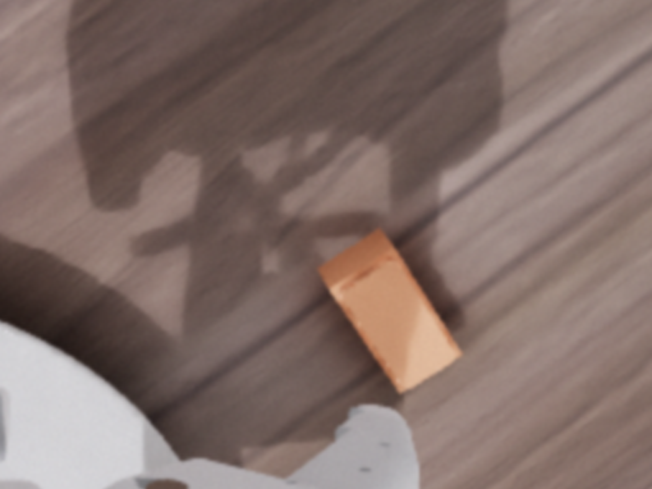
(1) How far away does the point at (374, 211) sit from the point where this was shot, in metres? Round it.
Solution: 0.27 metres
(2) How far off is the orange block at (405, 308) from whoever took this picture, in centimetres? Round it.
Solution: 26 centimetres
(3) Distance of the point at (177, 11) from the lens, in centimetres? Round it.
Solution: 24 centimetres
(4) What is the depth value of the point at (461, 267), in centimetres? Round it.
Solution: 28 centimetres
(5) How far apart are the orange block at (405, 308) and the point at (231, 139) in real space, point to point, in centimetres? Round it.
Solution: 5 centimetres
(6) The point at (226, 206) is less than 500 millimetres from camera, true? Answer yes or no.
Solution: yes
